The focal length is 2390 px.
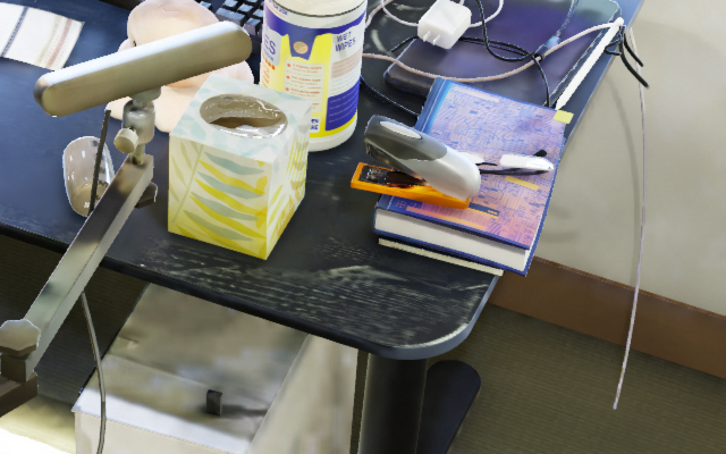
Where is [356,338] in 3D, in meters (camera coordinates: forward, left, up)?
(2.378, 0.006, -0.111)

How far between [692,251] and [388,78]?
2.587 feet

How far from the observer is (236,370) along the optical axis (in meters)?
2.725

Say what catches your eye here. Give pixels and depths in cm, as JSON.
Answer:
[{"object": "striped card", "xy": [50, 50], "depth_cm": 269.4}, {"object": "coloured box", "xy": [243, 216], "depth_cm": 242.3}, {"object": "white power adapter", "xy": [450, 17], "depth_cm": 272.6}, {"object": "notebook", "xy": [385, 241], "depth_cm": 247.8}]

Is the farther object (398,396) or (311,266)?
(398,396)

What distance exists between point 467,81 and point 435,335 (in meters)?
0.409

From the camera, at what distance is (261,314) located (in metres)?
2.407

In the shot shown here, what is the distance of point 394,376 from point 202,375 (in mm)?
291

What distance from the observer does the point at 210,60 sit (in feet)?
6.177

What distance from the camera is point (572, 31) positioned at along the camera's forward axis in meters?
2.781

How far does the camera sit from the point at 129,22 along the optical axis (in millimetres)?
2609

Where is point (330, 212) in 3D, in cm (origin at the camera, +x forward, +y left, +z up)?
(251.8, 3.4, 1.5)

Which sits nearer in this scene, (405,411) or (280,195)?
(280,195)

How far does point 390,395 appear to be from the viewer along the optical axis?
2.927 metres

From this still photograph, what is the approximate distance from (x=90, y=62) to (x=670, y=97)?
1.447m

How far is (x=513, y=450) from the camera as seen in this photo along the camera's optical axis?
10.806 feet

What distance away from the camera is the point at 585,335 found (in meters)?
3.484

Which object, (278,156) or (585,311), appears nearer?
(278,156)
